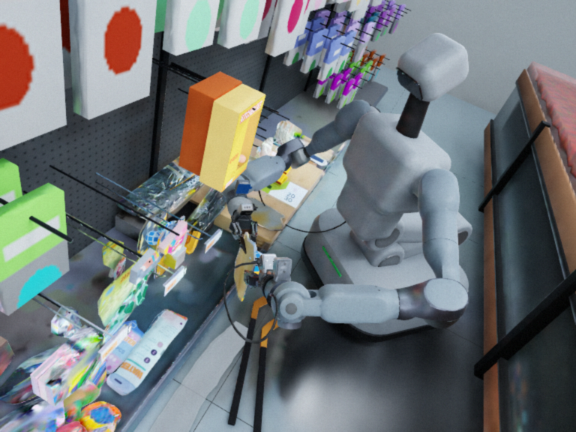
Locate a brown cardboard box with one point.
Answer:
(265,240)

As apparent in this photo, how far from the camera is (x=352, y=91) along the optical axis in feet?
9.400

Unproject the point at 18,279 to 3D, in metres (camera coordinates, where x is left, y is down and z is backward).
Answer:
(0.413, 0.097, -0.623)

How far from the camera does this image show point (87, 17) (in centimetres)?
53.4

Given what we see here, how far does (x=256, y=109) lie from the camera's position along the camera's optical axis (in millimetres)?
1127

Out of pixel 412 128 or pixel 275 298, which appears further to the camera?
pixel 412 128

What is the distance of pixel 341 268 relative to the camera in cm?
154.7

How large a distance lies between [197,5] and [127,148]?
0.713m

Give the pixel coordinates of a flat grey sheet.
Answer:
[223, 354]

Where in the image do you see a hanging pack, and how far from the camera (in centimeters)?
[174,246], 101.9 centimeters

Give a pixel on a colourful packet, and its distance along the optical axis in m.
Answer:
(99, 415), 0.985 m

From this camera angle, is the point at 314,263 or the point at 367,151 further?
the point at 314,263

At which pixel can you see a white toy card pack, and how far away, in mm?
[148, 349], 1140 mm

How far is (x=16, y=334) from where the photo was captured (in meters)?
1.093

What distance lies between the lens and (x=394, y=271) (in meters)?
1.568

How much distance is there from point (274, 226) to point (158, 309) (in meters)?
0.558

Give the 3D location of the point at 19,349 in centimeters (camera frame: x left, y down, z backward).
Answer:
(70.4, 35.1, -106.6)

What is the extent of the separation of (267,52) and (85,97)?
0.602 metres

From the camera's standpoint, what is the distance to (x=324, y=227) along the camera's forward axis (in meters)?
1.681

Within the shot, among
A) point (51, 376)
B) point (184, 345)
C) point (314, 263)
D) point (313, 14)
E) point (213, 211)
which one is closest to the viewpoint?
point (51, 376)

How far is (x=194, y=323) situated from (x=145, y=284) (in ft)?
0.685

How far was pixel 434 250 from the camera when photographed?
1.018 m
